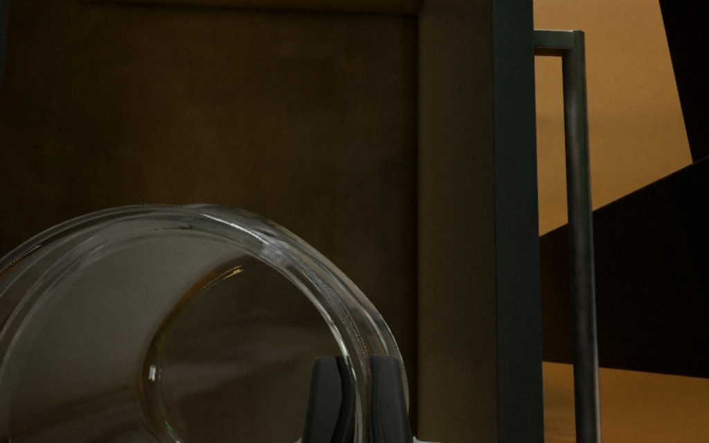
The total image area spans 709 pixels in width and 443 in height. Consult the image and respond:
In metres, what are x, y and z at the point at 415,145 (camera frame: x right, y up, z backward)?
(0.055, 0.068, -0.676)

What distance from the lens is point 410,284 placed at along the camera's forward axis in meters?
0.655

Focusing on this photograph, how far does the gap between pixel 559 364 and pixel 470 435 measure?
2.182 ft

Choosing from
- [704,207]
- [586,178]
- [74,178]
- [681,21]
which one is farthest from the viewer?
[74,178]

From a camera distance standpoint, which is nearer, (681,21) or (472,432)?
(681,21)

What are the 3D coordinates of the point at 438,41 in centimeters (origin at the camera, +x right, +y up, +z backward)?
(6.4, 13.7, -57.5)

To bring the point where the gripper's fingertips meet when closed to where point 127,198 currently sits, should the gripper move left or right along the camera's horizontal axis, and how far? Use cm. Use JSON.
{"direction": "left", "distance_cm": 19.6}

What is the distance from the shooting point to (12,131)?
658 millimetres

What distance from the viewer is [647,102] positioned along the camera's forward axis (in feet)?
3.681

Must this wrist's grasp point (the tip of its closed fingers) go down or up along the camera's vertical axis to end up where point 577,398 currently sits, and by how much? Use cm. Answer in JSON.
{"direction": "down", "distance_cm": 5.6}

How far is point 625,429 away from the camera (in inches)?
40.90

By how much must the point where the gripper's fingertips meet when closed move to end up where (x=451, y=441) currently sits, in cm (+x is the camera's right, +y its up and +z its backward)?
(6.1, -10.6, -33.5)

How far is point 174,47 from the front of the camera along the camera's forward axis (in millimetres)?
679

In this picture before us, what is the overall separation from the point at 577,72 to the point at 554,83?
0.736 metres

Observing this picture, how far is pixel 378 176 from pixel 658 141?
618 mm

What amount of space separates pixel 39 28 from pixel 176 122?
0.150 m

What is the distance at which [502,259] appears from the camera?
0.378 m

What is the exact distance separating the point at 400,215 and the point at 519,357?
306mm

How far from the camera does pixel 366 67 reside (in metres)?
0.686

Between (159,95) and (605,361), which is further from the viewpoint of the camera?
(159,95)

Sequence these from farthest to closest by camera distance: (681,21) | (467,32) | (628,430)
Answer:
(628,430) → (467,32) → (681,21)

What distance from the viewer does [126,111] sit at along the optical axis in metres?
0.667

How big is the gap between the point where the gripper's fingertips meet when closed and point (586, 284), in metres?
0.275

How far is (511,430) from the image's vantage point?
14.34 inches

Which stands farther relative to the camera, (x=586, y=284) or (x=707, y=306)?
(x=586, y=284)

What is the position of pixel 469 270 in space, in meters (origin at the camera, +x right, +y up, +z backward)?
(0.067, -0.029, -0.441)

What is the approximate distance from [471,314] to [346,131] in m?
0.287
